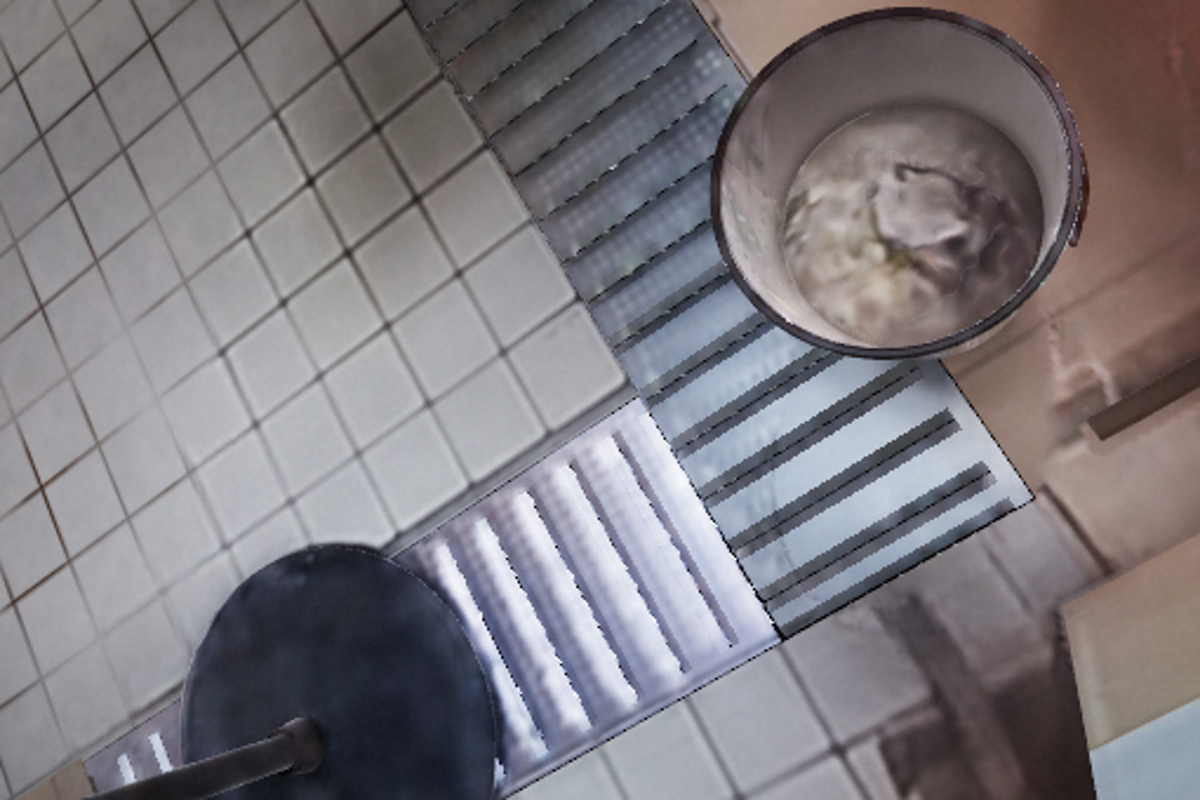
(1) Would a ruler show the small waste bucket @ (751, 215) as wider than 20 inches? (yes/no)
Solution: No
